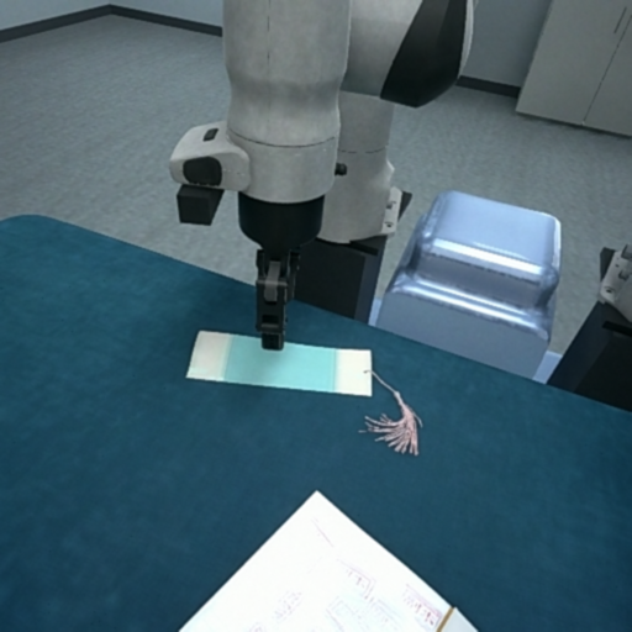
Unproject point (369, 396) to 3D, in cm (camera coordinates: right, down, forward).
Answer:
(6.0, 9.1, 55.2)

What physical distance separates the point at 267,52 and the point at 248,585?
39.3 cm

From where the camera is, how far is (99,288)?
0.65 metres

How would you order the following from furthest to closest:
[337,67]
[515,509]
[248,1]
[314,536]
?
1. [515,509]
2. [314,536]
3. [337,67]
4. [248,1]

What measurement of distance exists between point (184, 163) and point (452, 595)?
16.14 inches

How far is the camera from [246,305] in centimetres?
64.7

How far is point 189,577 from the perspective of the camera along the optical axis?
1.308ft

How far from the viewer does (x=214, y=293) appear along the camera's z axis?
0.66 metres

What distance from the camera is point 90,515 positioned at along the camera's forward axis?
1.405 ft

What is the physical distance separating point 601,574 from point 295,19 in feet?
1.65

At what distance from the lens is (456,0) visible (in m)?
0.35

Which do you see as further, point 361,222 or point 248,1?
point 361,222

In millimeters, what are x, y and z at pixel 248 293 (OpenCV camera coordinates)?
(-91, -31, 665)

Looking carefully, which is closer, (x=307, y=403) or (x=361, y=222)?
(x=307, y=403)

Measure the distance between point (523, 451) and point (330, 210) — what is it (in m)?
0.42

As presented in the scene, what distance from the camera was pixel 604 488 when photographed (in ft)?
1.61

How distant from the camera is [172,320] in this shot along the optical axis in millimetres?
614

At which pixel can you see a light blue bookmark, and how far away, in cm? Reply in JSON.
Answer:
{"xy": [259, 365], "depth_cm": 56.7}
